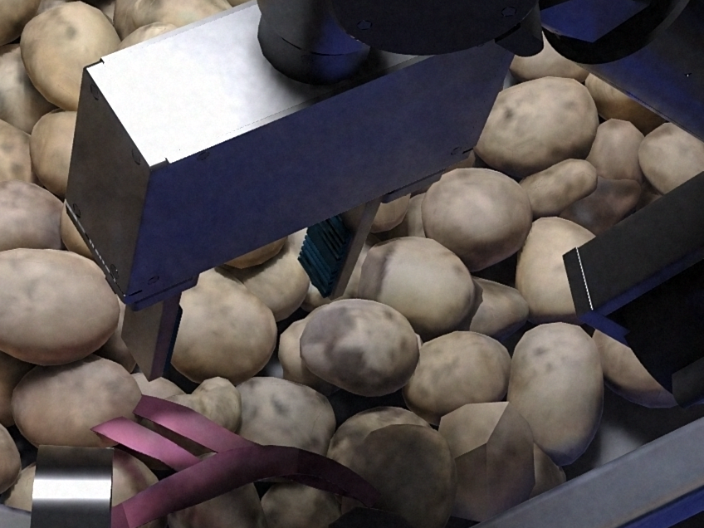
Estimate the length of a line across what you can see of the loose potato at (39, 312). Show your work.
Actual span ≈ 4.8 cm
Opposite edges: (38, 364), (42, 249)
Span in the image = √((42 - 38)² + (364 - 249)²) = 115 px
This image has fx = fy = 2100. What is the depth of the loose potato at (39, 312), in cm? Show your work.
Distance = focal length × actual span / span in the image = 2100 × 4.8 / 115 = 87.7 cm
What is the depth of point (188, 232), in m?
0.682
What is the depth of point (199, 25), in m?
0.665
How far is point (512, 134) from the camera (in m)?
0.946
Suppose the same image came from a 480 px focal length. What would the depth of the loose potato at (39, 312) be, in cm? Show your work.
Distance = focal length × actual span / span in the image = 480 × 4.8 / 115 = 20.0 cm
